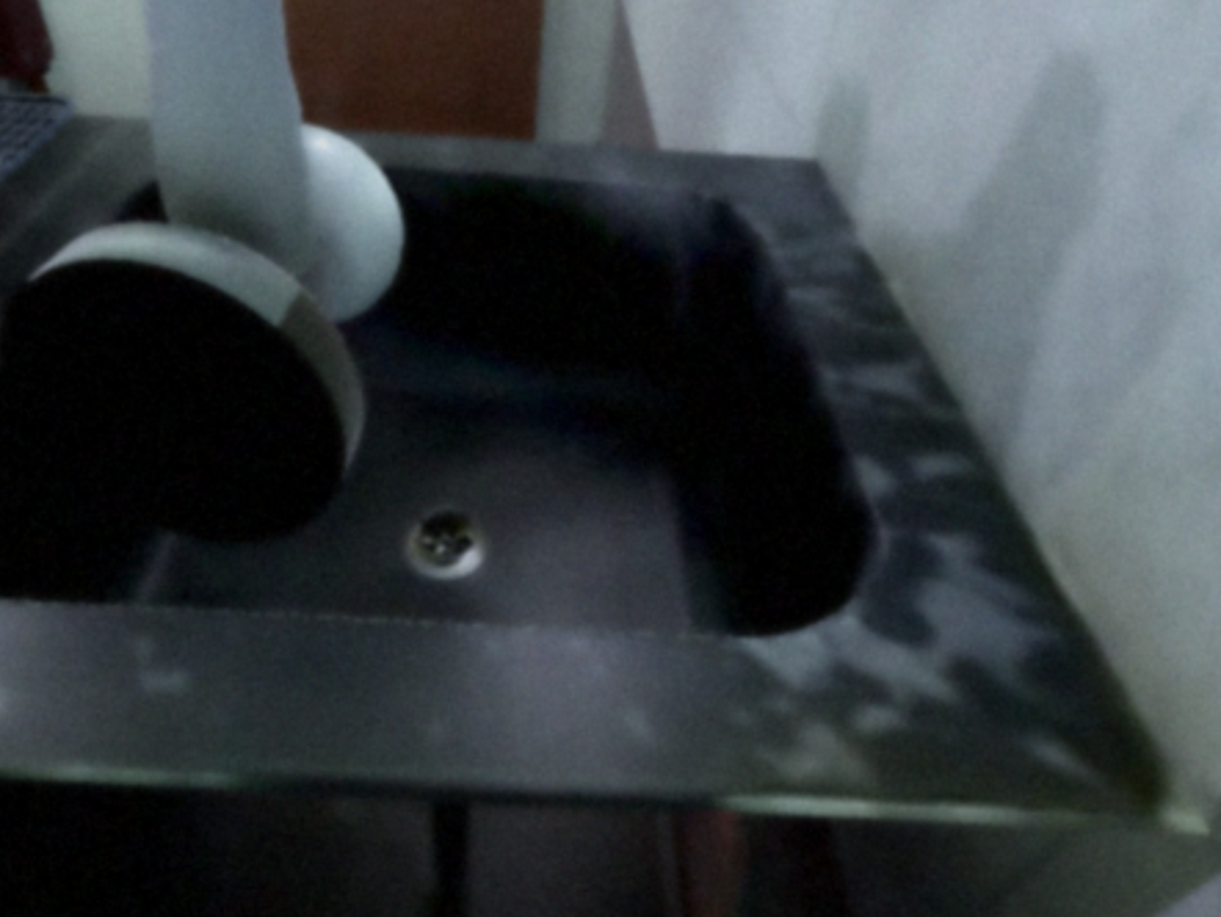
Tell me how wide the white faucet at (145, 374) is. Reply in plain English.

Something like 7.0 centimeters.

From where this photo was taken, how far away is the white faucet at (145, 374)? Reply in plain English.

About 16.0 centimeters.

